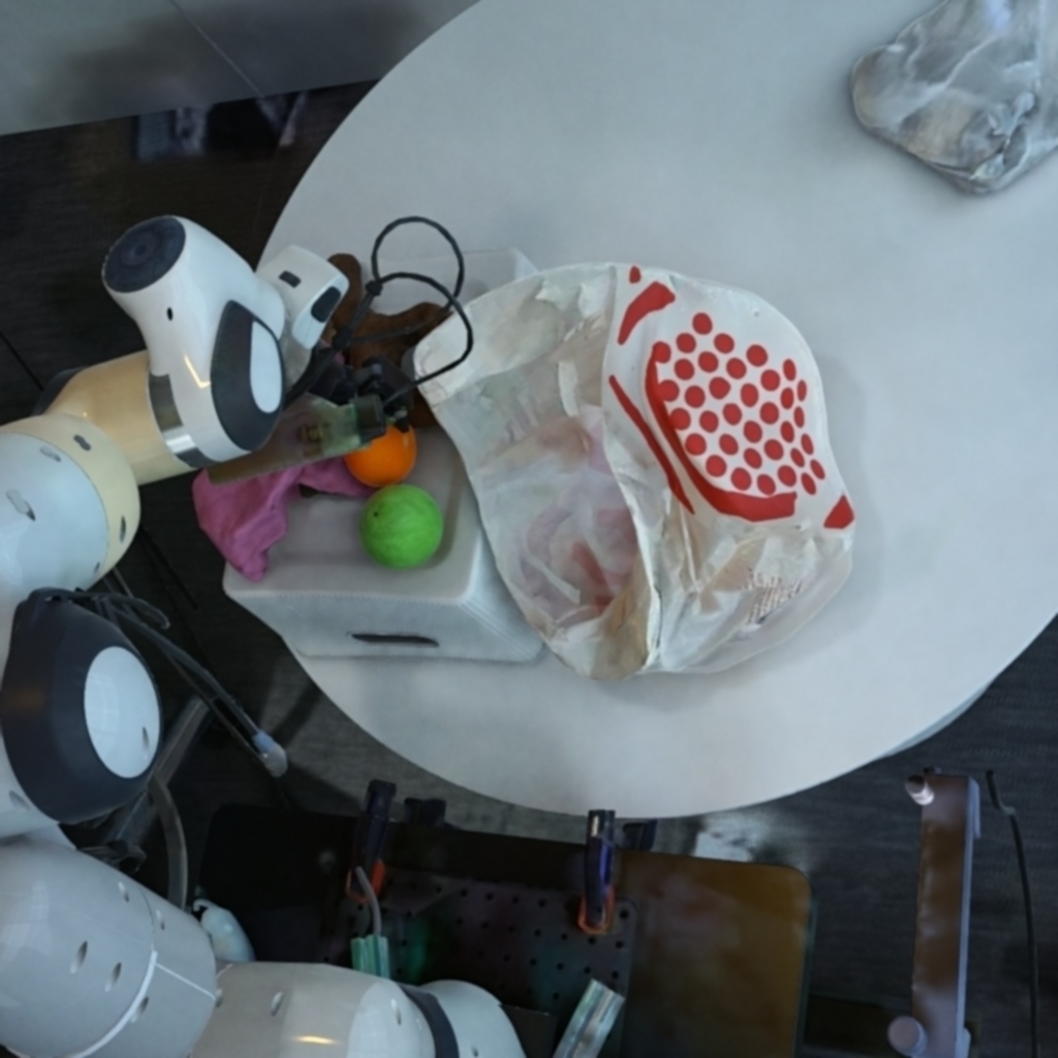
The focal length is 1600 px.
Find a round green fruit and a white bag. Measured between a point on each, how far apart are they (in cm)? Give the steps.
Round green fruit: pixel (403, 515), depth ≈ 141.8 cm
White bag: pixel (620, 458), depth ≈ 137.6 cm
Difference across the image ≈ 19.6 cm
Depth difference = 141.8 − 137.6 = 4.2 cm
Total distance = √(difference across the image² + depth difference²) = √(19.6² + 4.2²) = 20.0 cm
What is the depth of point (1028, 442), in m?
1.45
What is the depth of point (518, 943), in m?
1.40
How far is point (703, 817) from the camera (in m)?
2.26
